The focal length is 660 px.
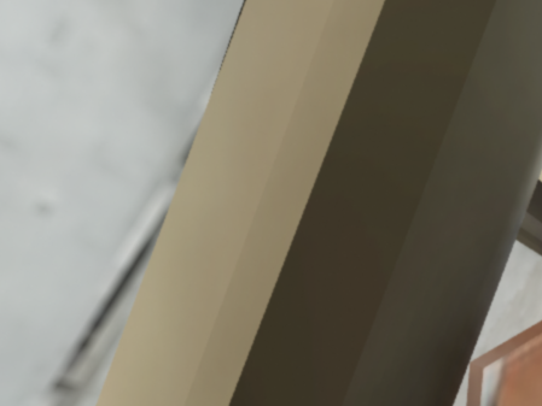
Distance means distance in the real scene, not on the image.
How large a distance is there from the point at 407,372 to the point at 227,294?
35 mm

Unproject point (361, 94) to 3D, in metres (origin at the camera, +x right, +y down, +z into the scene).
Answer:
(0.015, -0.018, 0.110)

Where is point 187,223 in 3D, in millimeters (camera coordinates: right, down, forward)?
(-15, 4, 127)

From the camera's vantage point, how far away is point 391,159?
0.105 m

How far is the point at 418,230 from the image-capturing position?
0.340 feet

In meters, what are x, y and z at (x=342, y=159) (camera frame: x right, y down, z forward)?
(0.012, -0.007, 0.108)

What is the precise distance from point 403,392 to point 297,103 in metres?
0.055

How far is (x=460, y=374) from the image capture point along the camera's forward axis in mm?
142

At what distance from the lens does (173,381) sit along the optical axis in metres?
0.119

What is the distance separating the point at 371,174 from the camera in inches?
4.17

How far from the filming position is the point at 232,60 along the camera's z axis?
0.432 feet

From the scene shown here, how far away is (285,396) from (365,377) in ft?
0.043

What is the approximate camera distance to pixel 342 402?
0.327ft

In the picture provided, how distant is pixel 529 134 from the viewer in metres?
0.127

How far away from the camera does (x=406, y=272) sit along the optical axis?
0.104 meters

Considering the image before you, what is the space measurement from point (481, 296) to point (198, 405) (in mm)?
62
